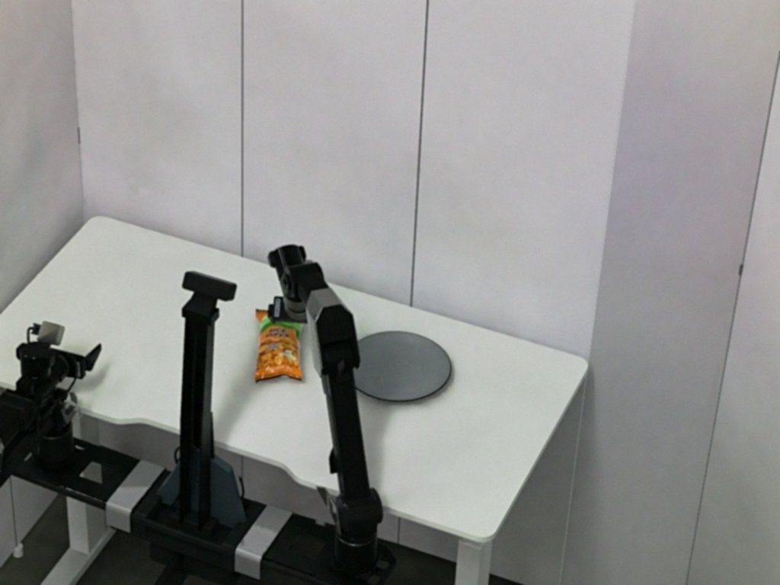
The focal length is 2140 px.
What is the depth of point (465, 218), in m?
4.44
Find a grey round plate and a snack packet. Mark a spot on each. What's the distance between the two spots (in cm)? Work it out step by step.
Grey round plate: pixel (394, 359), depth: about 446.6 cm
Snack packet: pixel (279, 362), depth: about 439.5 cm
Offset across the image: about 23.6 cm
Depth offset = 446.6 - 439.5 = 7.1 cm
Straight-line distance = sqrt(offset across the image^2 + depth offset^2) = sqrt(23.6^2 + 7.1^2) = 24.6 cm
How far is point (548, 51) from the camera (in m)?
4.13
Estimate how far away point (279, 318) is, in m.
4.27
